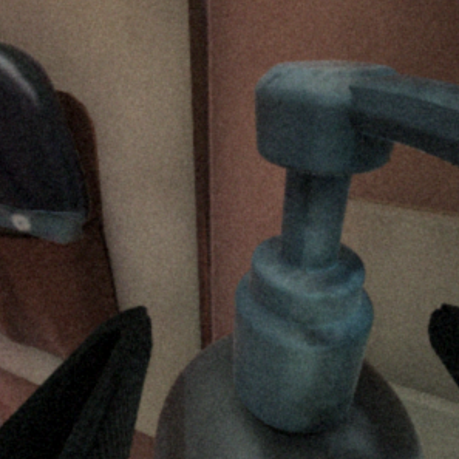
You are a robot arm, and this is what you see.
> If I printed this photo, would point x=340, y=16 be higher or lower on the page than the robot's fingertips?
higher
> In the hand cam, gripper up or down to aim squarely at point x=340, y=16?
up
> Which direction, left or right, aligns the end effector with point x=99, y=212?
left
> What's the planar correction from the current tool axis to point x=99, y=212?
117 mm left, 38 mm down
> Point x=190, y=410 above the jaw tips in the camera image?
no
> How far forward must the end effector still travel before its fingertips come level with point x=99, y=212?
212 mm
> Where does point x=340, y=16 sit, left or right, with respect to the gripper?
right
